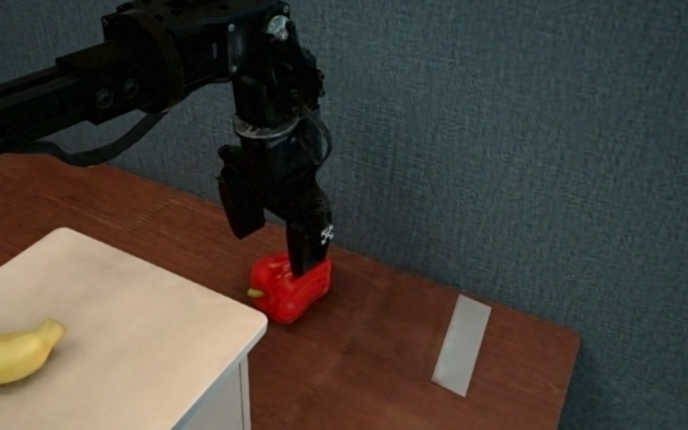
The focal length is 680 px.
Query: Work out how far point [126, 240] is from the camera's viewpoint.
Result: Measured from the camera, point [126, 240] is 0.559 m away.
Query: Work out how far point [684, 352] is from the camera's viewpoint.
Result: Measured from the camera, point [684, 352] is 0.476 m away.
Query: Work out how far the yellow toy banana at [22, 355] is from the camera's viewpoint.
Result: Measured from the camera, the yellow toy banana at [22, 355] is 0.306 m away.
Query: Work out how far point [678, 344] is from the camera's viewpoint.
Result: Measured from the camera, point [678, 344] is 0.475 m away.
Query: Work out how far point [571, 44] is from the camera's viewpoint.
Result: Measured from the camera, point [571, 44] is 0.399 m away.
